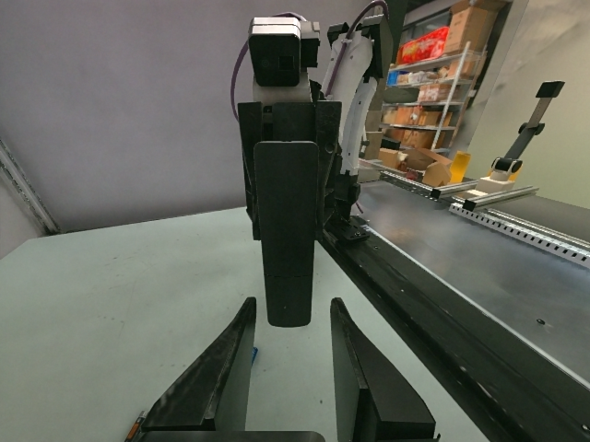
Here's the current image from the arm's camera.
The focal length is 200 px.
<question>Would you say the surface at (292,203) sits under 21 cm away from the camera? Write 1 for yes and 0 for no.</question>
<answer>1</answer>
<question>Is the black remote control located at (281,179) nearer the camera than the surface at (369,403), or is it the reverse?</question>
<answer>The surface at (369,403).</answer>
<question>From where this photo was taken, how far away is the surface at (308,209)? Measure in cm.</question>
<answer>12.7 cm.</answer>
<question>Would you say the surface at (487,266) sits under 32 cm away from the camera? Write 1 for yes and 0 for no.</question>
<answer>0</answer>
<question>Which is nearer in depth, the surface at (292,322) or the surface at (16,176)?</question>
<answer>The surface at (292,322).</answer>
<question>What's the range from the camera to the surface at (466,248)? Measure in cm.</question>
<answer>49.7 cm.</answer>
